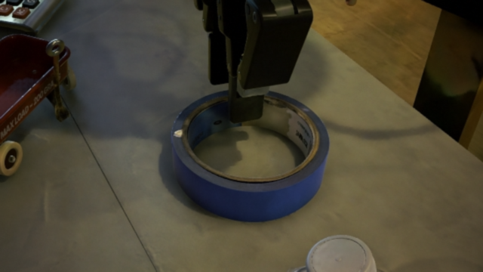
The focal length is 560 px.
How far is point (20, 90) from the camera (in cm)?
35.8
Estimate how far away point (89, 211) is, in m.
0.318
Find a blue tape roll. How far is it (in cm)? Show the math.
Pixel: (201, 190)
Edges: (172, 154), (327, 157)
Span in pixels = sqrt((327 - 172)**2 + (157 - 154)**2) = 155 px
Physical span ~ 8.9 cm
Depth = focal length * physical span / span in pixels = 560 * 8.9 / 155 = 32.2 cm
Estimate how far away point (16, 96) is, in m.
0.353
